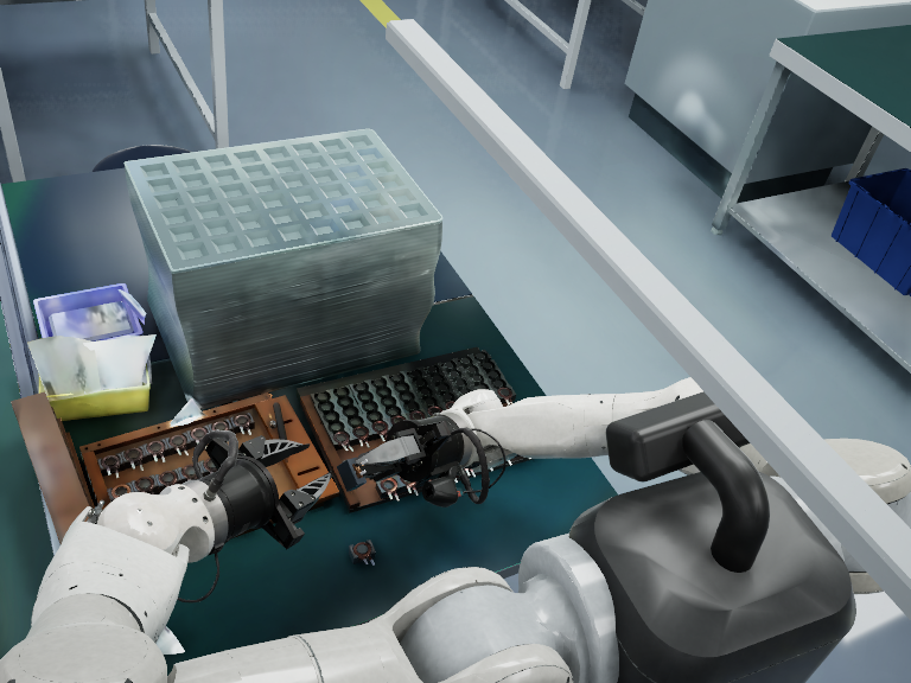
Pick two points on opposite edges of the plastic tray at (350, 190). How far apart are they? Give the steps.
Actual size ≈ 42.3 cm
Edge pixels: (147, 218), (406, 171)
Size in the image = √((406 − 147)² + (218 − 171)²) = 263 px
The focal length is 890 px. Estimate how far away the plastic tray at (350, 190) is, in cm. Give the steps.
Depth = focal length × actual size ÷ size in the image = 890 × 42.3 ÷ 263 = 143.1 cm
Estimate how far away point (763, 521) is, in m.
0.66
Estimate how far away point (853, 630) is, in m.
2.17
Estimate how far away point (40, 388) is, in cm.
132.9
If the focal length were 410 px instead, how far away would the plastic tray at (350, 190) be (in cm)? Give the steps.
Depth = focal length × actual size ÷ size in the image = 410 × 42.3 ÷ 263 = 65.9 cm
